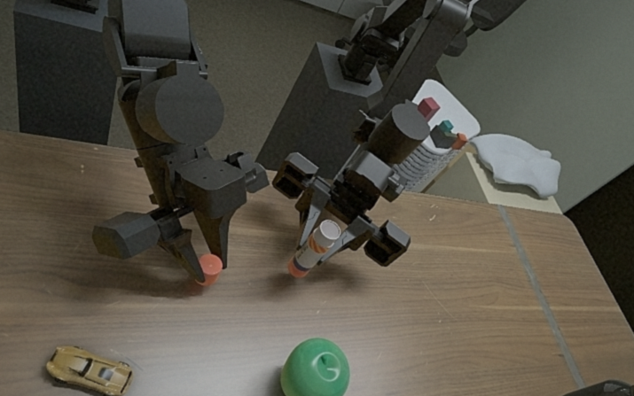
### Looking at this photo, what's the depth of the green toy apple at (309, 387) (centimetres)? Leave out the unit.
45.3

### Looking at this photo, what's the depth of the point at (279, 108) (centimetres)? Leave out the unit.
216.6

### Looking at this photo, what's the depth of the yellow toy car at (106, 374) (centimetres)? Leave out the unit.
43.7

### Looking at this photo, what's the depth of the point at (271, 202) (centimetres)? Leave out the unit.
66.1

### Looking at this photo, what's the depth of the point at (506, 159) (centimetres)? Leave out the unit.
165.4

